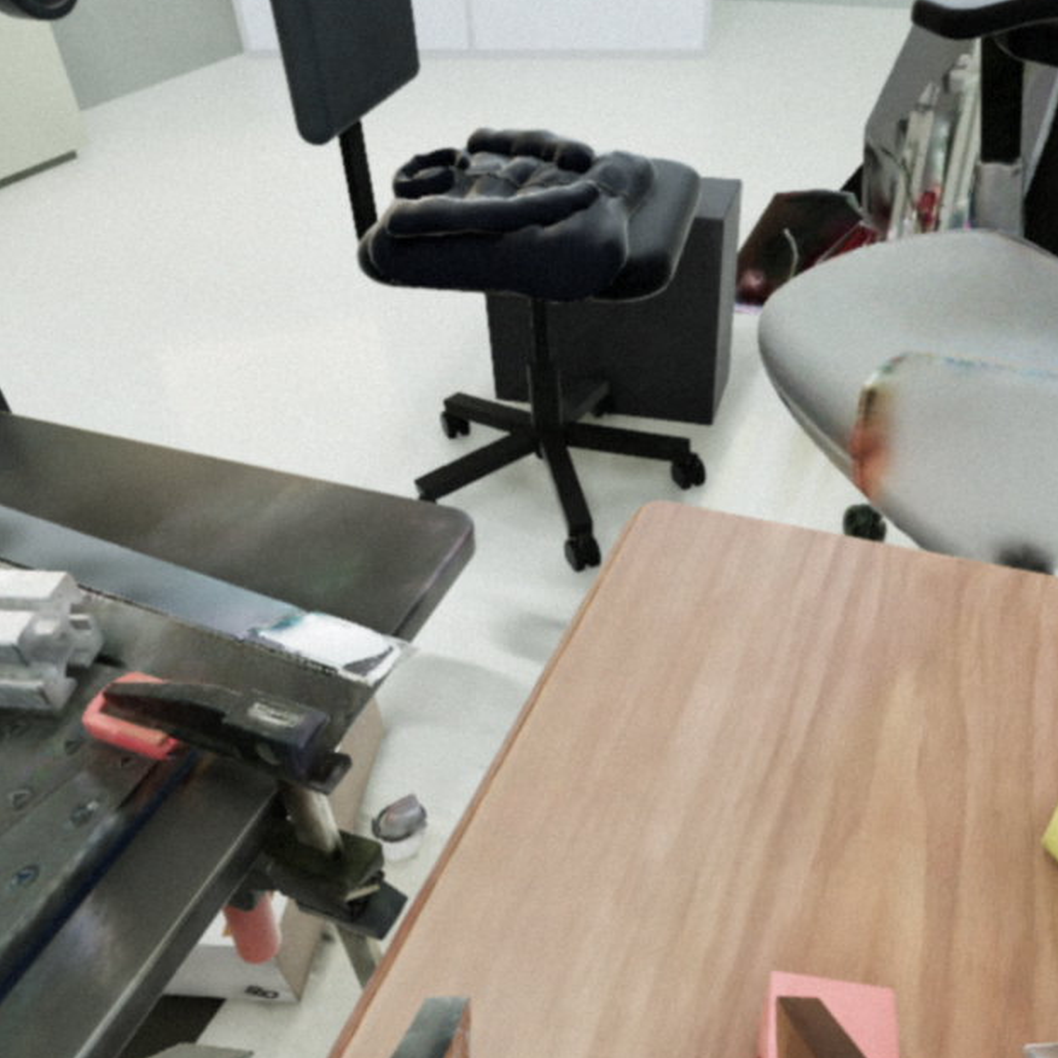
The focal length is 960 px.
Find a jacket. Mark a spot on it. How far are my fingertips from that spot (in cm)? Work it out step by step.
Where the fingertips would meet: pixel (621, 1055), depth ≈ 15.6 cm
Jacket: pixel (456, 209), depth ≈ 123.4 cm
Ahead = object depth − fingertip depth = 123.4 − 15.6 = 107.8 cm
Right of the fingertips ≈ -18.7 cm
Down from the fingertips ≈ -56.5 cm
Total distance = √(ahead² + right² + down²) = √(107.8² + (-18.7)² + (-56.5)²) = 123.1 cm
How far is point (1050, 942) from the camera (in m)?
0.27
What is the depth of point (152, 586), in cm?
42.3
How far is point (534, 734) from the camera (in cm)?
33.0
